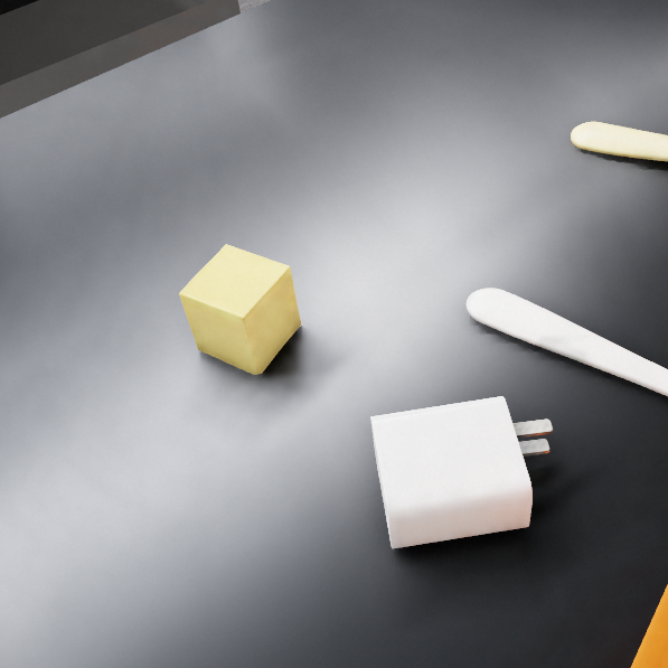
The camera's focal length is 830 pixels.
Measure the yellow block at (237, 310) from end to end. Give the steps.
Physical size: about 5.3 cm
Endpoints: (204, 353), (278, 261)
Size in pixels = sqrt((278 - 204)^2 + (353 - 261)^2) = 118 px
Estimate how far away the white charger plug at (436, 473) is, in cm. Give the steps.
Physical size: about 5.0 cm
Endpoints: (380, 482), (524, 460)
Size in pixels = sqrt((524 - 380)^2 + (482 - 460)^2) = 146 px
Depth = focal length * physical size / size in pixels = 830 * 5.0 / 146 = 28.4 cm
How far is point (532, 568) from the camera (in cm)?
29.4
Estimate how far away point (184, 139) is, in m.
0.474
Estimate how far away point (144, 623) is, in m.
0.293
